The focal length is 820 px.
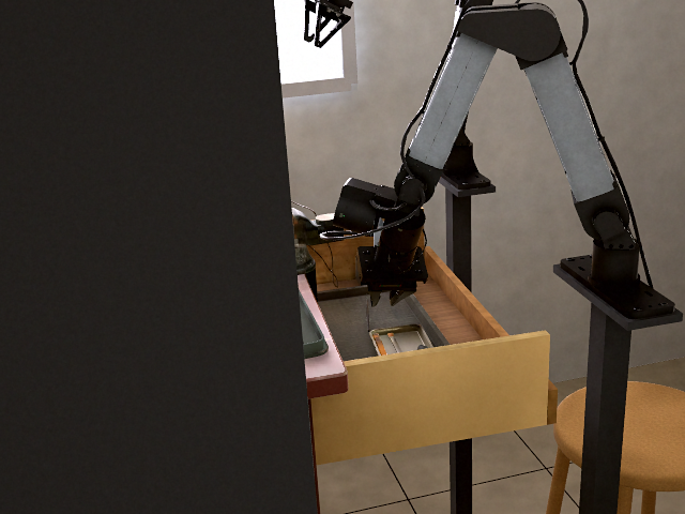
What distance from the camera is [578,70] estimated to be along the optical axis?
7.608ft

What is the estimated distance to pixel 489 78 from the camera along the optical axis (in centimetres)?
225.8

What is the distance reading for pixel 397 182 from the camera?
3.738ft

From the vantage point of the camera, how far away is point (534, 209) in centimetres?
243.6

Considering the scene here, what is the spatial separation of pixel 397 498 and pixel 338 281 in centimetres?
78.0

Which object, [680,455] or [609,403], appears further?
[680,455]

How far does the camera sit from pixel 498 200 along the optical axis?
2.395 metres

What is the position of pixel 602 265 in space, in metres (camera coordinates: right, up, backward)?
(0.358, -0.011, -1.137)

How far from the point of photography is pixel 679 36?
2.366 meters

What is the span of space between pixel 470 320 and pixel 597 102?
1170 mm

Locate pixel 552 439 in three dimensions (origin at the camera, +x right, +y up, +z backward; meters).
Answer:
(0.608, -0.528, -2.386)

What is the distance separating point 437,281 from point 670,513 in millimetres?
962

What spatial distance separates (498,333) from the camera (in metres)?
1.341

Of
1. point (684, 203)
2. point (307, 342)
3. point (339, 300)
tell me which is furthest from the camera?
point (684, 203)

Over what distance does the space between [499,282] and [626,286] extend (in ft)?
4.448

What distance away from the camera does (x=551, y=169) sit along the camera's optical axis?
2.406 metres

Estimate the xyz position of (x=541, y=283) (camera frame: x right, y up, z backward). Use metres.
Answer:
(0.609, -0.080, -2.532)

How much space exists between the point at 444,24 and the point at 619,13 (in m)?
0.518

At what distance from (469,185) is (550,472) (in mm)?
998

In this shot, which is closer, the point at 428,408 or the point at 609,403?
the point at 428,408

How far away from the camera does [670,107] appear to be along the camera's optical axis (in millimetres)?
2439

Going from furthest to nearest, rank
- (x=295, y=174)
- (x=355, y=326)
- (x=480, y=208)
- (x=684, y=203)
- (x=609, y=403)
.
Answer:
(x=684, y=203), (x=480, y=208), (x=295, y=174), (x=355, y=326), (x=609, y=403)
